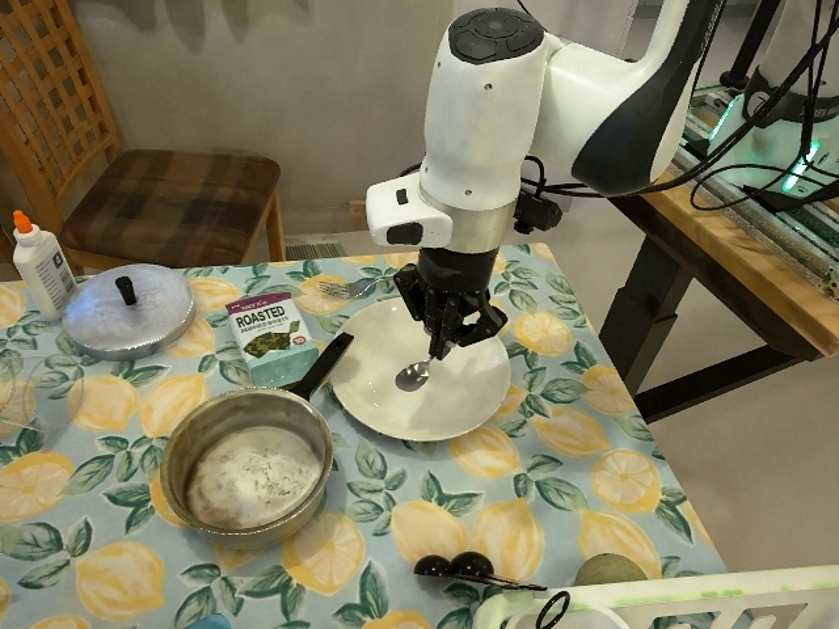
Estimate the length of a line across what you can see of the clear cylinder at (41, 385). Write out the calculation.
True size ≈ 8.4 cm
Opposite edges: (41, 355), (41, 433)
Size in pixels = 433 − 355 = 78 px
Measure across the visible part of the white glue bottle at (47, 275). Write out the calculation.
True size ≈ 5.4 cm
Opposite edges: (26, 286), (68, 266)
Size in pixels = √((68 − 26)² + (286 − 266)²) = 47 px
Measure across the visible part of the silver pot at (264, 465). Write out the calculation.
True size ≈ 15.2 cm
Opposite edges: (244, 388), (309, 517)
Size in pixels = √((309 − 244)² + (517 − 388)²) = 144 px
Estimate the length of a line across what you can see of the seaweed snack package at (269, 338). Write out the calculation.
True size ≈ 8.2 cm
Opposite edges: (239, 351), (305, 325)
Size in pixels = √((305 − 239)² + (351 − 325)²) = 71 px
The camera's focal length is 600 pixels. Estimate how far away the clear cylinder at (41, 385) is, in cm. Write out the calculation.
Depth = focal length × true size ÷ size in pixels = 600 × 8.4 ÷ 78 = 64.6 cm
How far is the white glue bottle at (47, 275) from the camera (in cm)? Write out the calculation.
Depth = focal length × true size ÷ size in pixels = 600 × 5.4 ÷ 47 = 68.9 cm
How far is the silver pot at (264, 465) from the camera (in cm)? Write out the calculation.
Depth = focal length × true size ÷ size in pixels = 600 × 15.2 ÷ 144 = 63.3 cm
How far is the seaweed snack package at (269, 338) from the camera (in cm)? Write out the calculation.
Depth = focal length × true size ÷ size in pixels = 600 × 8.2 ÷ 71 = 69.3 cm
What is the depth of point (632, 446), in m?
0.697
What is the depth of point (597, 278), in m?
2.042
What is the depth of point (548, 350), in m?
0.790
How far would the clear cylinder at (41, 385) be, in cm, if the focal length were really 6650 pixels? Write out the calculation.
Depth = focal length × true size ÷ size in pixels = 6650 × 8.4 ÷ 78 = 716.2 cm
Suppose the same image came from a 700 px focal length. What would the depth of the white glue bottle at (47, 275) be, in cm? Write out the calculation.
Depth = focal length × true size ÷ size in pixels = 700 × 5.4 ÷ 47 = 80.4 cm
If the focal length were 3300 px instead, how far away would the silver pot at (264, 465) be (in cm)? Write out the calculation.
Depth = focal length × true size ÷ size in pixels = 3300 × 15.2 ÷ 144 = 348.3 cm
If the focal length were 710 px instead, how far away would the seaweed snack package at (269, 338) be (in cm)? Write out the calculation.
Depth = focal length × true size ÷ size in pixels = 710 × 8.2 ÷ 71 = 82.0 cm
